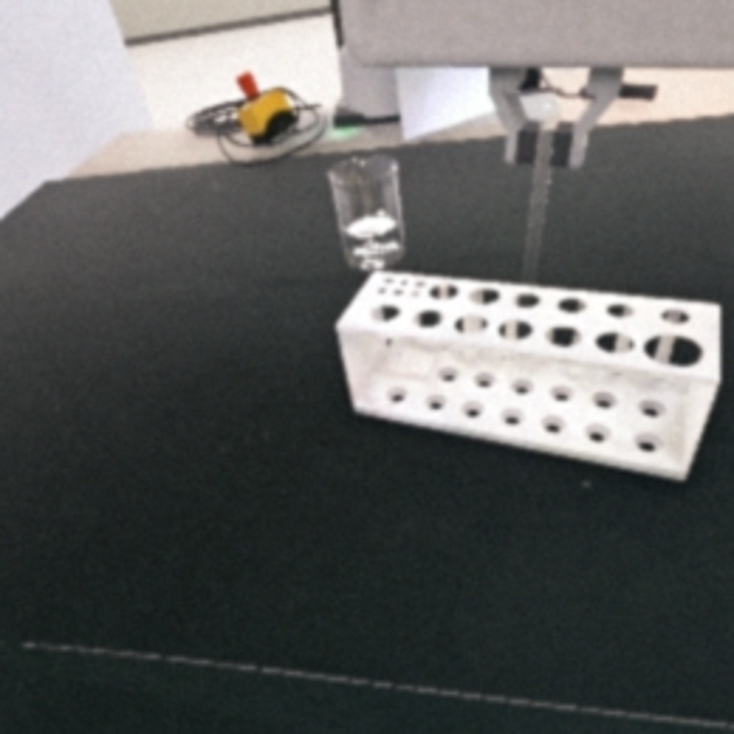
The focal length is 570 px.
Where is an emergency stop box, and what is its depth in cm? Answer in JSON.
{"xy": [255, 117], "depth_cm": 91.4}
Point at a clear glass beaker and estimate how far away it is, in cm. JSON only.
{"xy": [376, 204], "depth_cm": 55.8}
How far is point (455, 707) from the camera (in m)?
0.280
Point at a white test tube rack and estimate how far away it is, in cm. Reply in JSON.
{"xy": [430, 357], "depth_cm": 46.2}
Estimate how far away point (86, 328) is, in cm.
61.4
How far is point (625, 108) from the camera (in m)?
0.835
